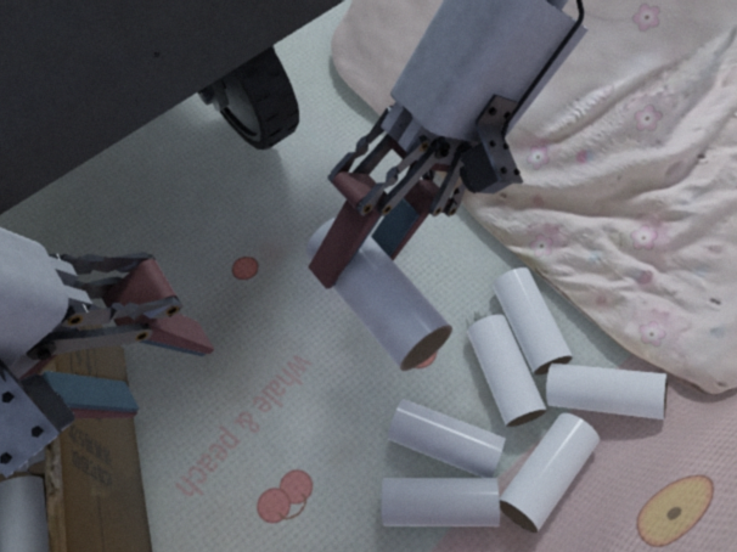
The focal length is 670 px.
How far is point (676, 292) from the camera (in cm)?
61.7
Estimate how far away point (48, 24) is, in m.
0.443
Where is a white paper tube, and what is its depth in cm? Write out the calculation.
Pixel: (399, 336)
Edges: (350, 263), (432, 354)
Apparent span = √((432 - 350)² + (354 - 263)²) = 122 px
Physical span ≈ 7.8 cm
Distance = focal length · physical span / apparent span = 670 · 7.8 / 122 = 42.8 cm
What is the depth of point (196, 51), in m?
0.540
